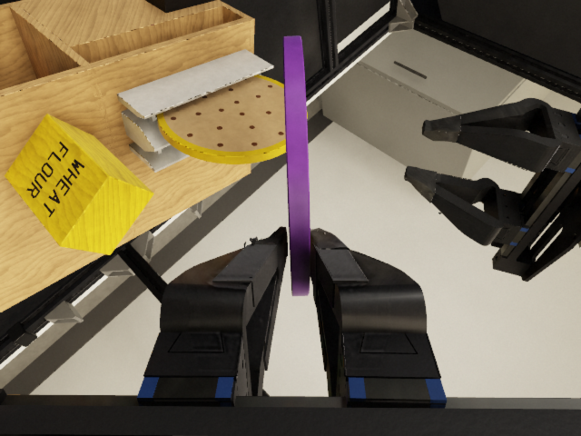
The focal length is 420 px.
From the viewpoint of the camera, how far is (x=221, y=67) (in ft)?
1.10

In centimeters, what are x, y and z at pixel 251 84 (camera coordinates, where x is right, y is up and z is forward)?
(-3.2, 10.7, 33.5)

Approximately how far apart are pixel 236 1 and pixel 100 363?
158.1 centimetres

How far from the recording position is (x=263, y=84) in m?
0.34

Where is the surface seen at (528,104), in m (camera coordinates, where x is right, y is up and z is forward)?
(0.152, 0.073, 0.268)

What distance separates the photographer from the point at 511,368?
144.4 centimetres

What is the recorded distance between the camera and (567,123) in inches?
10.06

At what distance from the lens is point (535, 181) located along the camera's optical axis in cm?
29.4

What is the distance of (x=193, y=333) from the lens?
97mm

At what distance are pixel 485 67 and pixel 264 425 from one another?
5.612 ft

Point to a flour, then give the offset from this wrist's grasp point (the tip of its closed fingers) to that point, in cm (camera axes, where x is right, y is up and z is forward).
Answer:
[56, 155], offset (-14.6, 4.7, 9.0)

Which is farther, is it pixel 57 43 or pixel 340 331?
pixel 57 43

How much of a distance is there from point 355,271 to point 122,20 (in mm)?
310

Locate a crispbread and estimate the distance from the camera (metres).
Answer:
(293, 178), 0.133 metres

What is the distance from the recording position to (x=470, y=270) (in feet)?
5.36

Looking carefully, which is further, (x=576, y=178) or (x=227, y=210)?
(x=227, y=210)

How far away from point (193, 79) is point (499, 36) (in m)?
0.53

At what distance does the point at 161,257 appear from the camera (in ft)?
6.04

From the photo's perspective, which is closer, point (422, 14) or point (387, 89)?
point (422, 14)
